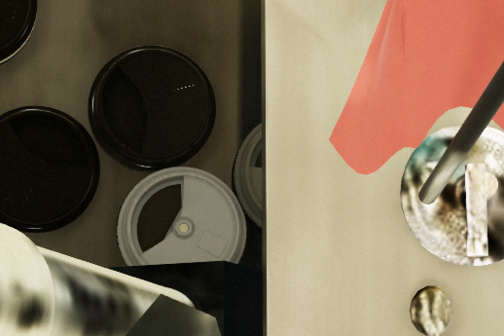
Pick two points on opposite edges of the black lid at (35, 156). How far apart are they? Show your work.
Actual size ≈ 9.4 cm
Opposite edges: (35, 105), (35, 233)
Size in the image = 233 - 105 = 128 px
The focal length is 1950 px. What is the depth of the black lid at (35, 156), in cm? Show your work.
Depth = focal length * actual size / size in the image = 1950 * 9.4 / 128 = 143.2 cm
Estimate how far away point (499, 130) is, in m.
1.142
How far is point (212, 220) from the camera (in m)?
1.399
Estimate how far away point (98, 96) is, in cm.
140.9
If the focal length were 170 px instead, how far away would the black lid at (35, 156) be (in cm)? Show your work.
Depth = focal length * actual size / size in the image = 170 * 9.4 / 128 = 12.5 cm
